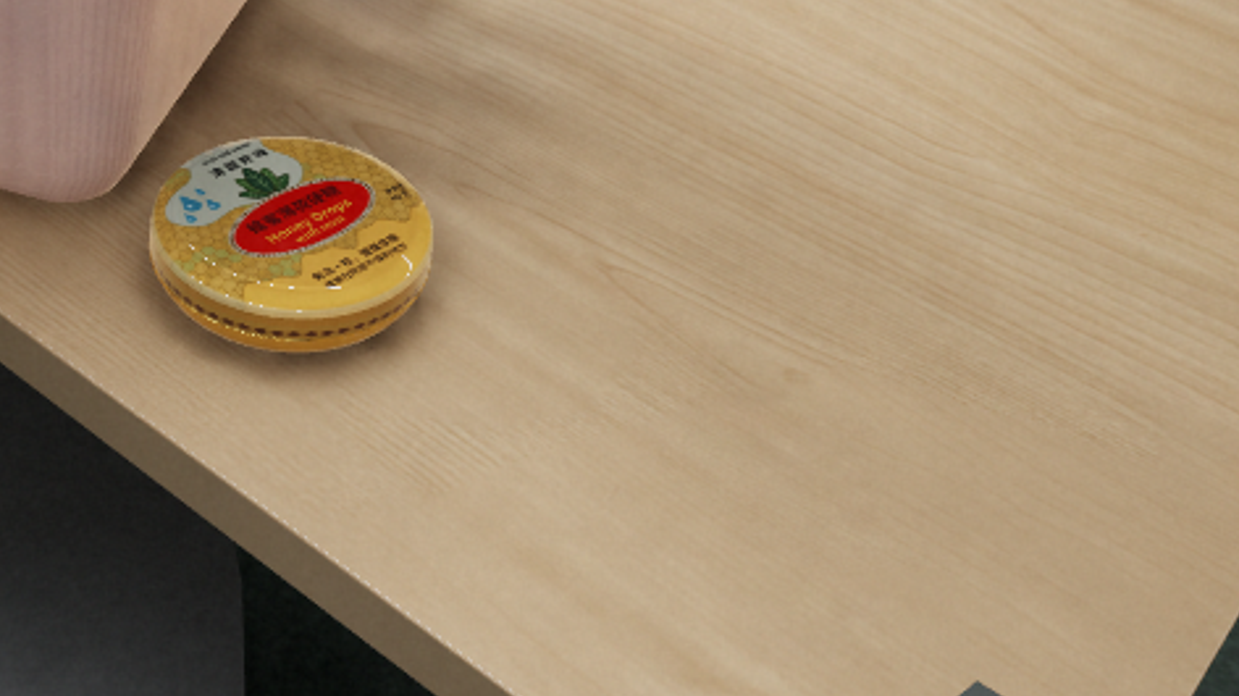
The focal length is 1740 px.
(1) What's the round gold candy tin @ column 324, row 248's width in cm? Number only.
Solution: 7.1
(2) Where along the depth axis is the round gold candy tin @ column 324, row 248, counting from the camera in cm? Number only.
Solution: 43.0
